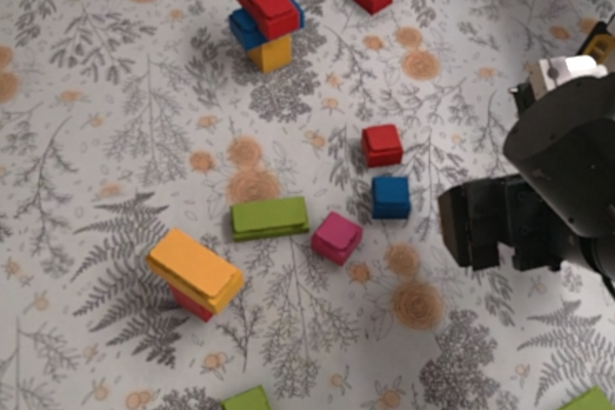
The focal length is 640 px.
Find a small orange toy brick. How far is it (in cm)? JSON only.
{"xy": [270, 57], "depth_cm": 61.4}
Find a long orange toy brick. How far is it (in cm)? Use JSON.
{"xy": [171, 257], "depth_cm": 45.0}
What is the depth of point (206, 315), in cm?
48.2
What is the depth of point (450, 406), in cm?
47.2
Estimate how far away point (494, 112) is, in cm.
62.2
